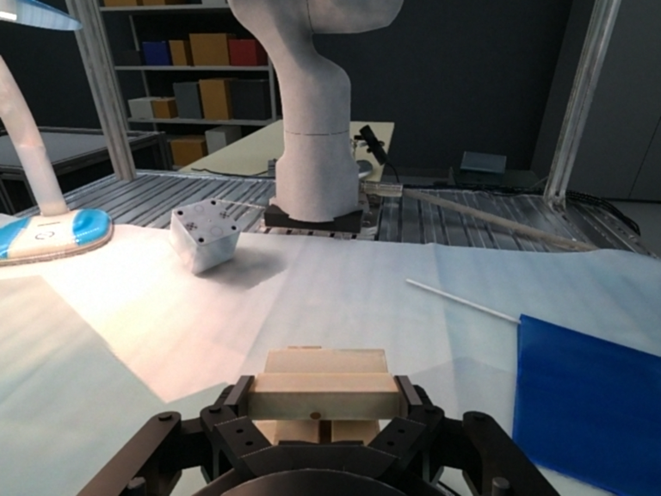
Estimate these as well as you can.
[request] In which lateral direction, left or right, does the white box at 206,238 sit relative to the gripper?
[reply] left
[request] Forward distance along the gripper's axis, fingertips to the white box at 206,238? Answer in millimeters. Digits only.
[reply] 306
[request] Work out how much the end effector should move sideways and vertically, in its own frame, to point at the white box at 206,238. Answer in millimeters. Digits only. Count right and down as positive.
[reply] [-166, -79]
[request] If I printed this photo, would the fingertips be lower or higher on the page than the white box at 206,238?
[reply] lower
